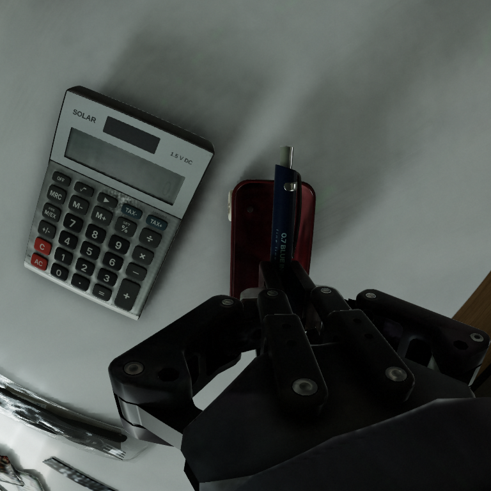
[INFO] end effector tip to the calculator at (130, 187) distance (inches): 4.2
